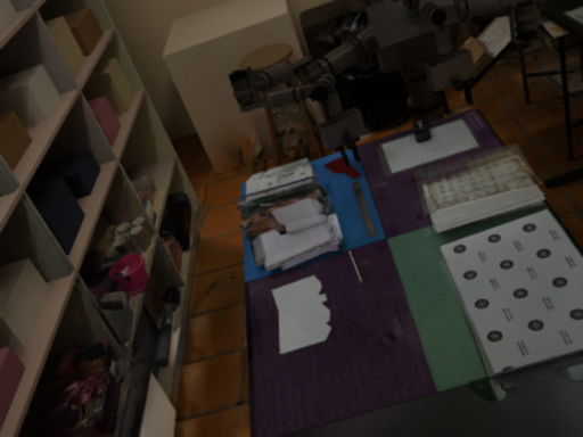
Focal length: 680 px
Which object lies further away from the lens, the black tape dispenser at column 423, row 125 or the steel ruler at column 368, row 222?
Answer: That's the black tape dispenser.
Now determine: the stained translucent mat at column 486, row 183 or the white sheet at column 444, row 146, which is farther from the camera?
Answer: I think the white sheet.
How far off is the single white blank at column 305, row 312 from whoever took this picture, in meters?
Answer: Around 1.86 m.
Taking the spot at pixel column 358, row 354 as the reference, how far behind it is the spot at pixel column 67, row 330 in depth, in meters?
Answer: That's about 0.75 m.
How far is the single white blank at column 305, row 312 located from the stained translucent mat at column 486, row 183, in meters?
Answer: I get 0.66 m.
